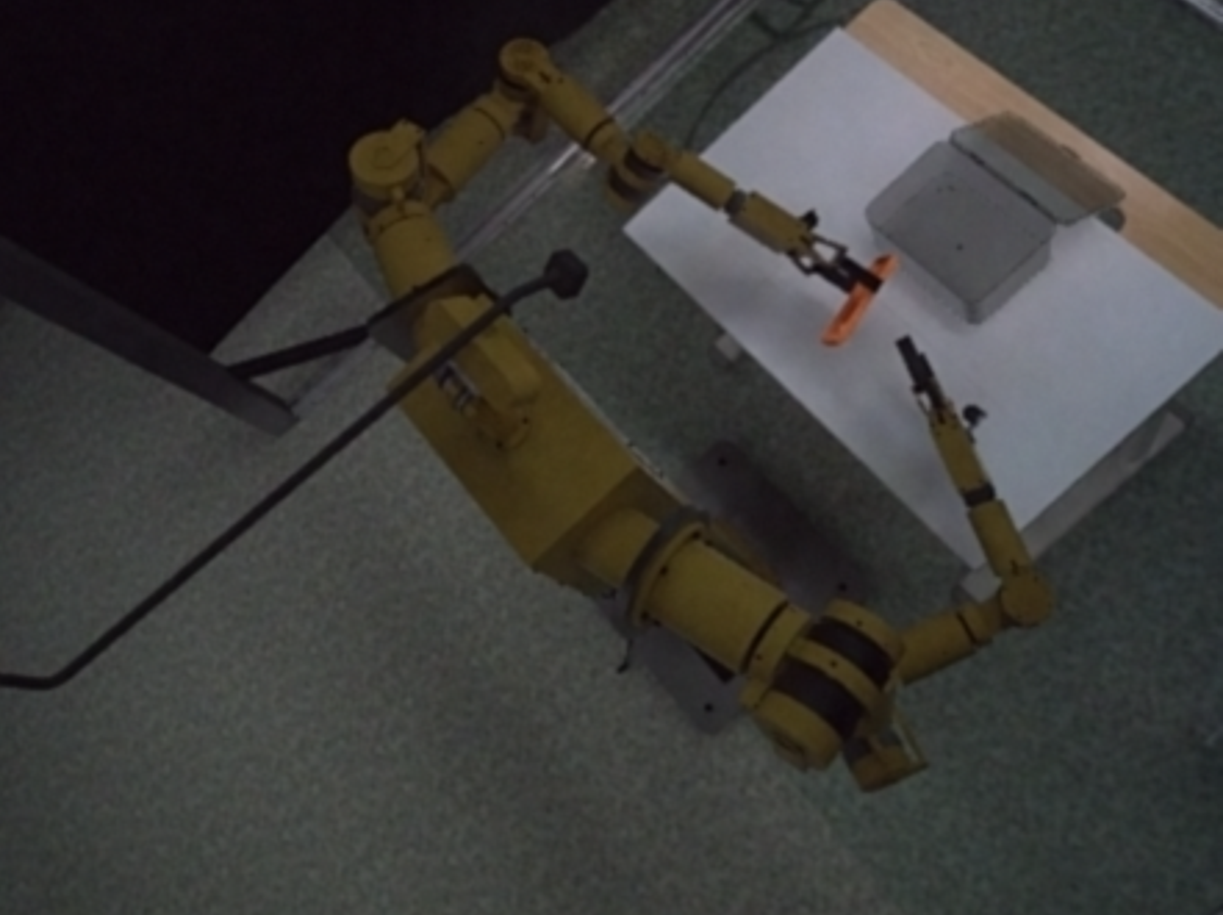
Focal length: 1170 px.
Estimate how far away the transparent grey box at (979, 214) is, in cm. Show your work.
Real size ≈ 31.8 cm
Edge pixels: (909, 277), (1058, 144)
Size in pixels = √((1058 - 909)² + (277 - 144)²) = 200 px
Distance = focal length × real size / size in pixels = 1170 × 31.8 / 200 = 186.0 cm
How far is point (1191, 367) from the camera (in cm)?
163.9
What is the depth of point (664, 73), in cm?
281.1
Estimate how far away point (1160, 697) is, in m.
2.081
